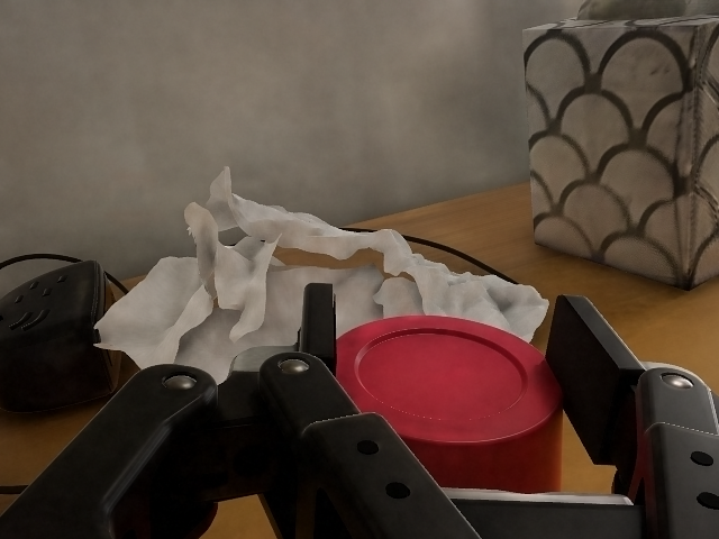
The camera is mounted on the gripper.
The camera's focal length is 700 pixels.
Q1. Could you check which is nearer to the camera, the spot at 439,209 or the spot at 716,71?
A1. The spot at 716,71.

Q2. Estimate the true distance between the black cable seen at 417,240 and the spot at 716,71. Round it.
A2. ~20 cm.

Q3. The spot at 439,209 and the spot at 620,528: distance? Round it.
A3. ~45 cm.

Q4. Give me the depth of the spot at 257,52. Round it.
A4. ~52 cm.

